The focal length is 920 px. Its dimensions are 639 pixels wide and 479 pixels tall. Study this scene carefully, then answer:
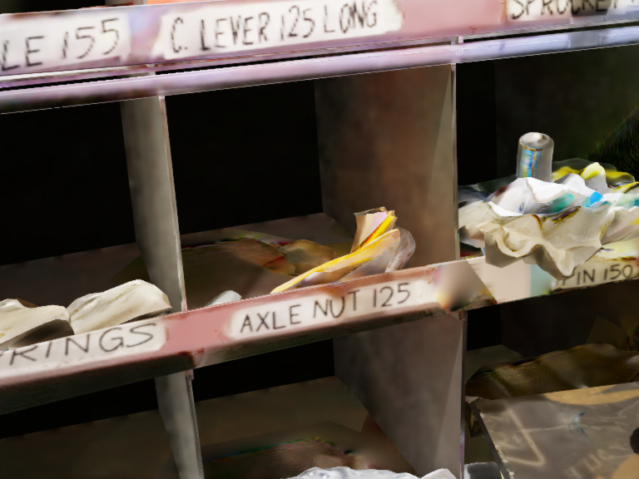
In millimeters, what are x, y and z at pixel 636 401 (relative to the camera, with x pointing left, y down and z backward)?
(-272, 139, -789)

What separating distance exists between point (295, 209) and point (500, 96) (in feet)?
0.967

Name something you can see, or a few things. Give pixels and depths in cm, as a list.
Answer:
- crumpled parts packet (575, 192): 72.2 cm
- beige plastic bag (570, 234): 74.0 cm

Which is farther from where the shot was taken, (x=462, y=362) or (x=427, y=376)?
(x=427, y=376)

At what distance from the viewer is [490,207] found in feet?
2.528

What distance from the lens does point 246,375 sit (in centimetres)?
115.9

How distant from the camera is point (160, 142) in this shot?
0.695 metres

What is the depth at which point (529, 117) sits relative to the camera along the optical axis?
109.2 cm

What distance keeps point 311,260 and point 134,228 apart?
0.283 meters

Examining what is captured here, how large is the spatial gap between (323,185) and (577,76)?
32.4cm

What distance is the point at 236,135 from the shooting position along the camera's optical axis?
3.571 feet

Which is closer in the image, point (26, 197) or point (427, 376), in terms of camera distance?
point (427, 376)

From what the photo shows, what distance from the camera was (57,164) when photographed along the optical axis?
1.038 meters

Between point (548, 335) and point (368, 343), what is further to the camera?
point (548, 335)

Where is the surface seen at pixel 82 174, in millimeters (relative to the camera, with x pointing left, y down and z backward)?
(270, -74, -1048)

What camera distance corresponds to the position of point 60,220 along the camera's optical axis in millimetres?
1052

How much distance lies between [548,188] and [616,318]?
308 millimetres

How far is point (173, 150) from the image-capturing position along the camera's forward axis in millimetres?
1071
